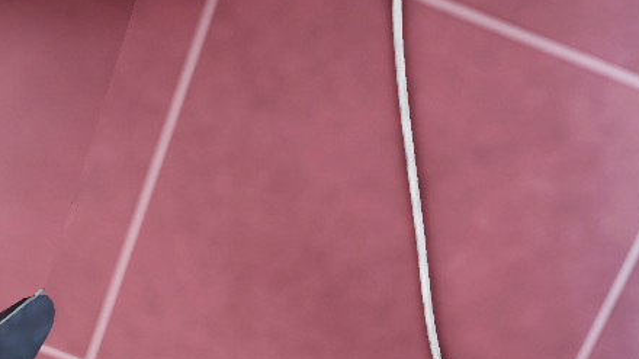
my fingertips and the thin cable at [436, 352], less than 5in apart? (yes/no)
no
Move the jaws to point at the surface at [73, 333]: how far each way? Roughly is fine.
left: 9in, down: 9in
to reach the surface at [607, 217] do the jaws go right? (yes/no)
yes
Question for the scene: gripper goes 4in ahead in its facing direction — is the surface at [73, 333] still beyond it? (yes/no)
yes
How far must the end effector move forward until its tips are level with the surface at [607, 217]? Roughly is fine.
roughly 8in
